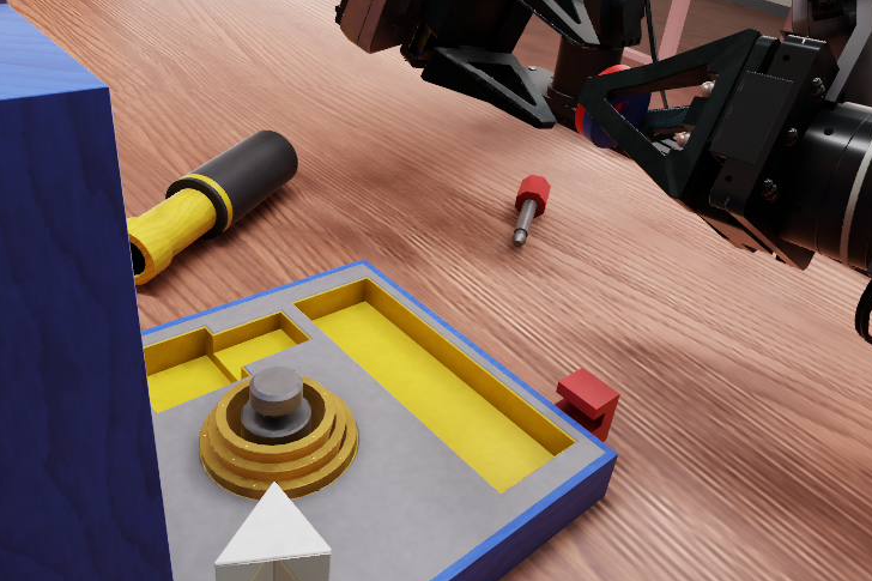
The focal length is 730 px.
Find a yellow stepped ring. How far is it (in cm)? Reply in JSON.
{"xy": [228, 457], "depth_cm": 25.9}
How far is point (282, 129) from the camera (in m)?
0.613
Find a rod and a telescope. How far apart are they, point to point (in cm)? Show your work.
Rod: pixel (532, 191), depth: about 52.8 cm
Telescope: pixel (215, 205), depth: about 43.1 cm
Difference across the image: about 19.3 cm
Depth difference = 52.8 - 43.1 = 9.7 cm
Distance = sqrt(difference across the image^2 + depth difference^2) = sqrt(19.3^2 + 9.7^2) = 21.6 cm
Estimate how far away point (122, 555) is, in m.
0.135
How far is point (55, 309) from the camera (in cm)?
10.4
